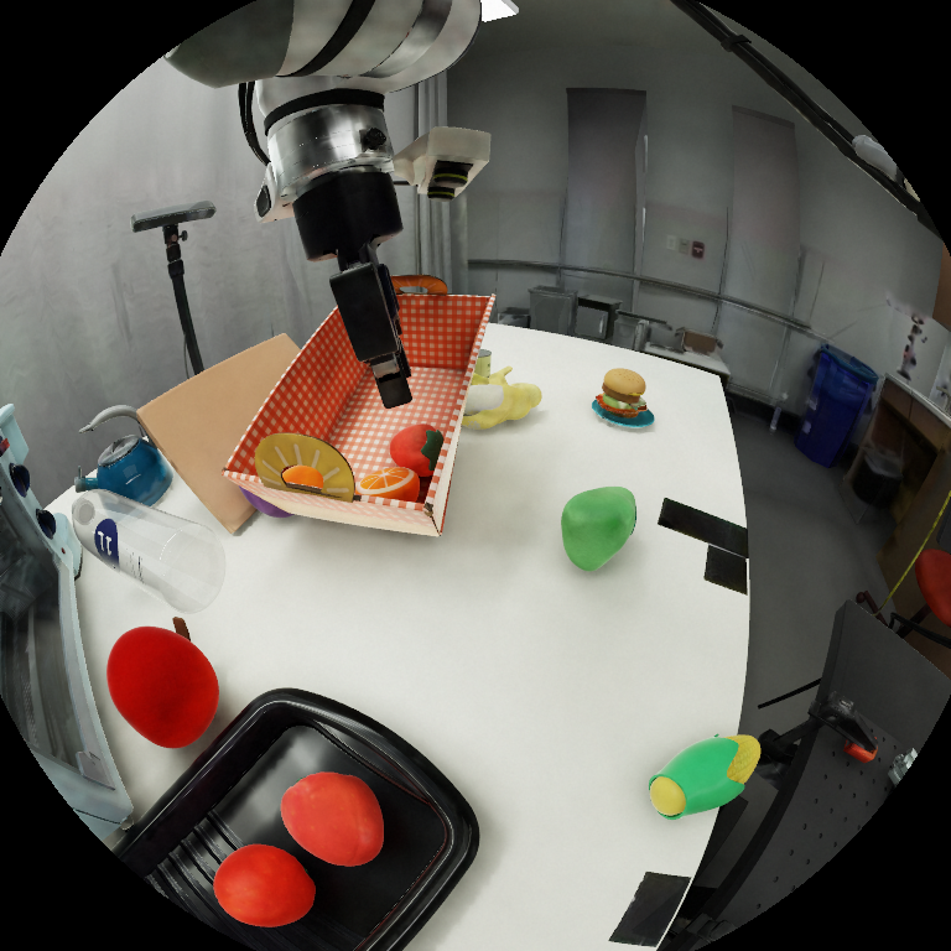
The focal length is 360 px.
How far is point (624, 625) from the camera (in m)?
0.240
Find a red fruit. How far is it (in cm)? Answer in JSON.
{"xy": [177, 701], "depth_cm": 12.4}
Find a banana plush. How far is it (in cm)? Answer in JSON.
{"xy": [484, 394], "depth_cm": 45.5}
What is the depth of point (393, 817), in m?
0.132
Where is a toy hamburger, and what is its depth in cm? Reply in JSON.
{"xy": [622, 388], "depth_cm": 47.2}
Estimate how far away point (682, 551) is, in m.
0.297
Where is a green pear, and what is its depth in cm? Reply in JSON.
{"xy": [607, 528], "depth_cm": 24.3}
